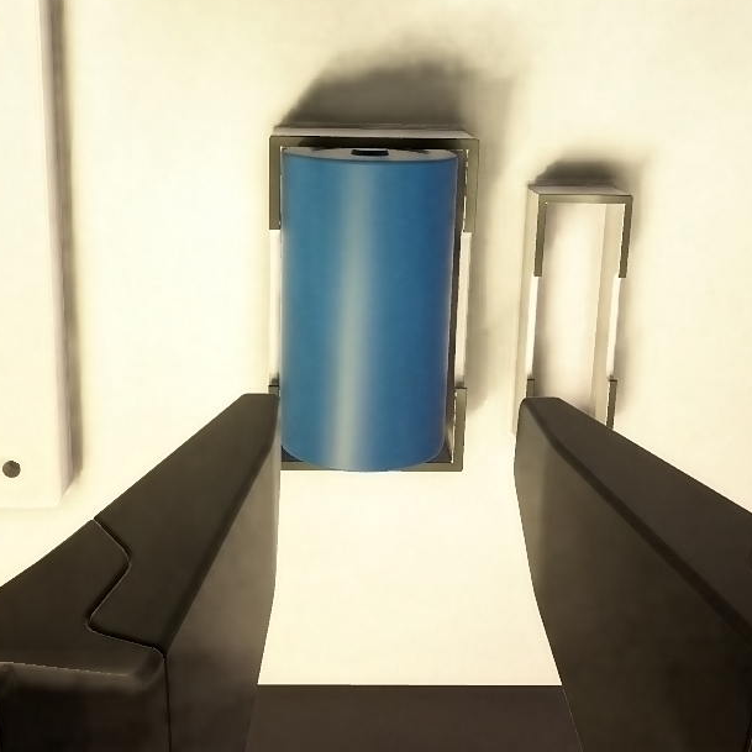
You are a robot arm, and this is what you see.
Operator question: is the spot at (708, 319) to the gripper's left in this view? Yes or no?
Answer:
no
What's the range from the camera to the large blue cylinder located at (341, 352), in cm? Digits only.
Answer:
18
How far away along the pointing direction is the spot at (708, 319) from the gripper fingertips, in cm? Digits only.
Answer:
10
